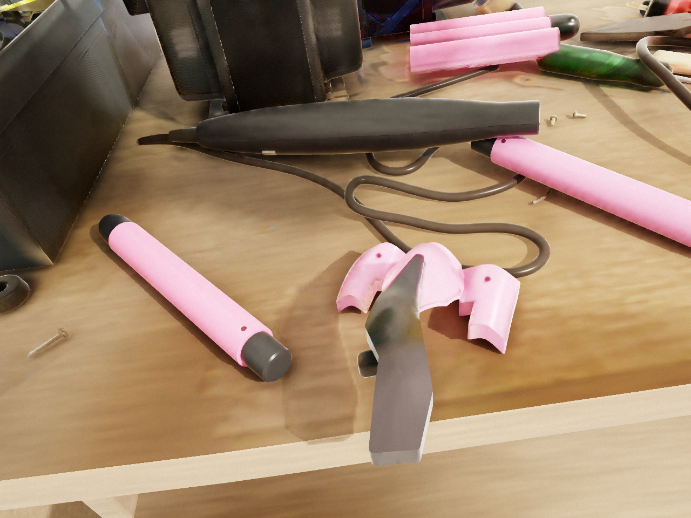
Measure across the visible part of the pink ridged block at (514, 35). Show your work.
Actual size ≈ 12.8 cm
Edge pixels: (410, 48), (580, 27)
Size in the image = √((580 - 410)² + (48 - 27)²) = 171 px
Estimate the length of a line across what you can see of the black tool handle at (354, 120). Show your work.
Actual size ≈ 3.1 cm
Edge pixels: (353, 99), (356, 153)
Size in the image = √((356 - 353)² + (153 - 99)²) = 54 px
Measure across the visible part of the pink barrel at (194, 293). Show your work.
Actual size ≈ 1.9 cm
Edge pixels: (180, 311), (206, 279)
Size in the image = √((206 - 180)² + (311 - 279)²) = 41 px
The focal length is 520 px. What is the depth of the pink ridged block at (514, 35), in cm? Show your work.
Depth = focal length · actual size / size in the image = 520 · 12.8 / 171 = 38.9 cm
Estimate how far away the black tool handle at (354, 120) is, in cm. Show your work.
Depth = focal length · actual size / size in the image = 520 · 3.1 / 54 = 29.9 cm
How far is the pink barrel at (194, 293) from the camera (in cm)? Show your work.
Depth = focal length · actual size / size in the image = 520 · 1.9 / 41 = 24.1 cm
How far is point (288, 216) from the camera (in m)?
0.30
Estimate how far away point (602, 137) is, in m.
0.31
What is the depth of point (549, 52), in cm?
36.6
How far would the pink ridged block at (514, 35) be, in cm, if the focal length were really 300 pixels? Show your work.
Depth = focal length · actual size / size in the image = 300 · 12.8 / 171 = 22.5 cm
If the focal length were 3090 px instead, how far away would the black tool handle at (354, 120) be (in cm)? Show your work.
Depth = focal length · actual size / size in the image = 3090 · 3.1 / 54 = 177.4 cm
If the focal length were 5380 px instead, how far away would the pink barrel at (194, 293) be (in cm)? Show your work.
Depth = focal length · actual size / size in the image = 5380 · 1.9 / 41 = 249.3 cm
